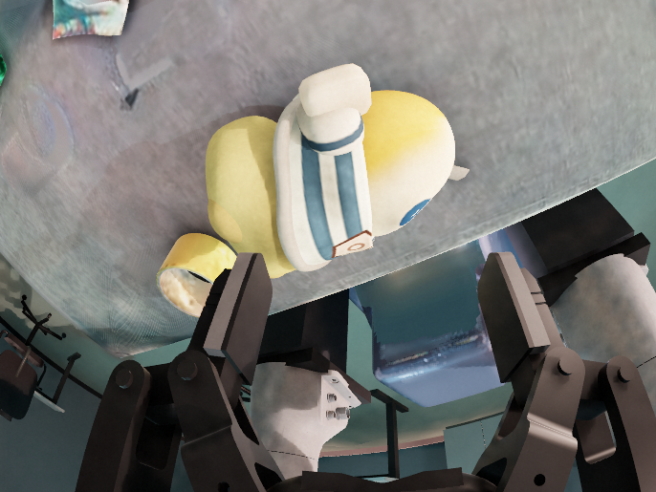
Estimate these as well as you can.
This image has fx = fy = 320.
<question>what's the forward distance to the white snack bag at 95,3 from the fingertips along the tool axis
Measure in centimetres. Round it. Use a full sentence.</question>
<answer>In the gripper's forward direction, the gap from the tips to the white snack bag at 95,3 measures 15 cm.</answer>
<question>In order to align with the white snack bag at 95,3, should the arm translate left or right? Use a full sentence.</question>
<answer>For alignment with the white snack bag at 95,3, the direction of travel is left.</answer>
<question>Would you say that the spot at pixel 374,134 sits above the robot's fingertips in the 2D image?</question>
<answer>Yes.</answer>
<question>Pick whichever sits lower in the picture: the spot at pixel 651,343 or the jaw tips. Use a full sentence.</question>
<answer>The spot at pixel 651,343 is lower in the picture.</answer>
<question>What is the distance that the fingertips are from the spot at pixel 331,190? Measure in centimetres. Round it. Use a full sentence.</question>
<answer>Distance from the claw tips to the spot at pixel 331,190 is estimated at 6 cm.</answer>
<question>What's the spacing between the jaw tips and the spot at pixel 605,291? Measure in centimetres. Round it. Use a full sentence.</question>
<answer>Right now, the spot at pixel 605,291 is 34 cm from the gripper tips.</answer>
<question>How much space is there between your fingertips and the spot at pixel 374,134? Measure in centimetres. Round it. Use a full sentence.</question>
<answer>The straight-line distance between the gripper tips and the spot at pixel 374,134 is 8 cm.</answer>
